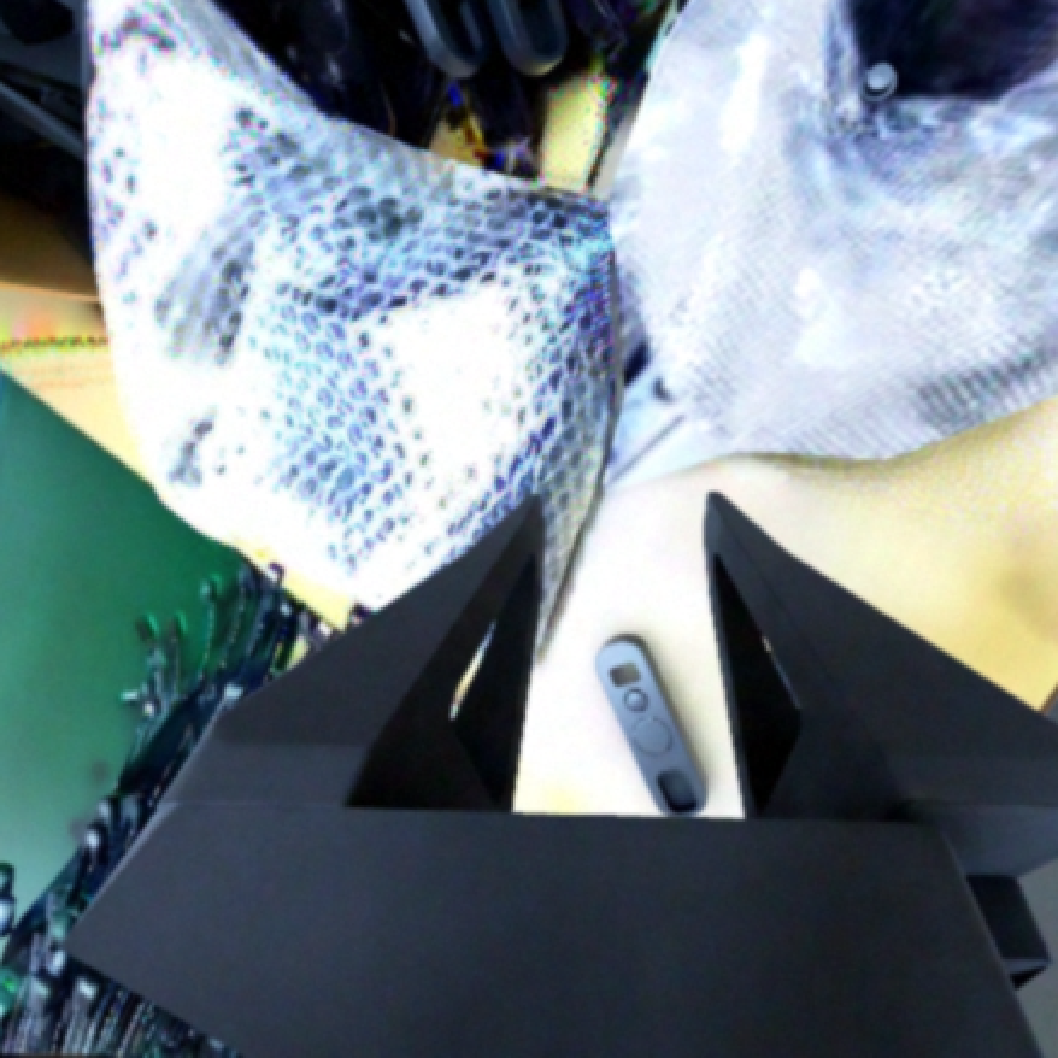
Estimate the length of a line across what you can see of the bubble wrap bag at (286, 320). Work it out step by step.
Real size ≈ 20.4 cm
Endpoints: (169, 508), (398, 142)
Apparent size = √((398 − 169)² + (508 − 142)²) = 432 px
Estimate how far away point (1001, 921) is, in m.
0.049
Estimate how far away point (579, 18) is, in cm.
19.6
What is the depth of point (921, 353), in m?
0.162
